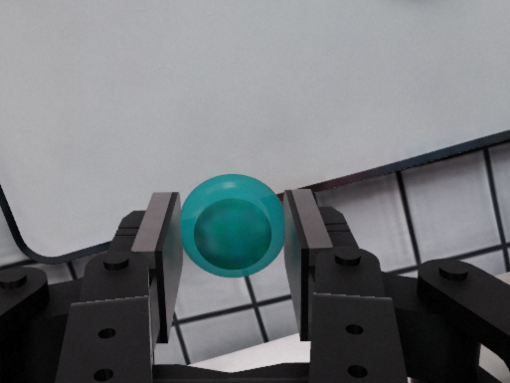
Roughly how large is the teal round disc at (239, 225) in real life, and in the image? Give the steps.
True size ≈ 2.8 cm
Edge pixels: (180, 225), (285, 225)
Size in the image = 285 − 180 = 105 px
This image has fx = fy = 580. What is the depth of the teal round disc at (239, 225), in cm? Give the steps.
Depth = focal length × true size ÷ size in the image = 580 × 2.8 ÷ 105 = 15.5 cm
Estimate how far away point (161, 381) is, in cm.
8.2
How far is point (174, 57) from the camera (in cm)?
23.4
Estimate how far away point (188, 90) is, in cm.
23.8
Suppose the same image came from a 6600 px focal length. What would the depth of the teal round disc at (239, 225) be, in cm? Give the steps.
Depth = focal length × true size ÷ size in the image = 6600 × 2.8 ÷ 105 = 176.0 cm
